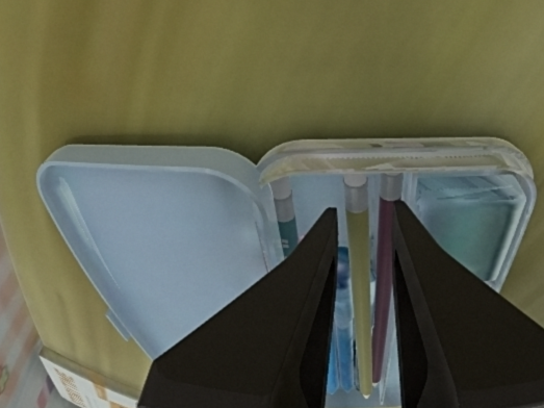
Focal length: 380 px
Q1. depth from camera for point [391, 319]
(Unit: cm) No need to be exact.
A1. 16 centimetres

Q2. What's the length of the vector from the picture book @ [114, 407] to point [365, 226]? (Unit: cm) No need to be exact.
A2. 39 centimetres

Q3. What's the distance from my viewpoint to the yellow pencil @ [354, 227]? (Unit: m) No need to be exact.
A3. 0.12 metres

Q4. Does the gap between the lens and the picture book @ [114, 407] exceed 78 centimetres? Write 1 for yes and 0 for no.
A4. 0

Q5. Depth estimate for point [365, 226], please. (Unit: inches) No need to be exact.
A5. 5 inches

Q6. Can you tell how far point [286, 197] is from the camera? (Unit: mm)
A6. 125 millimetres

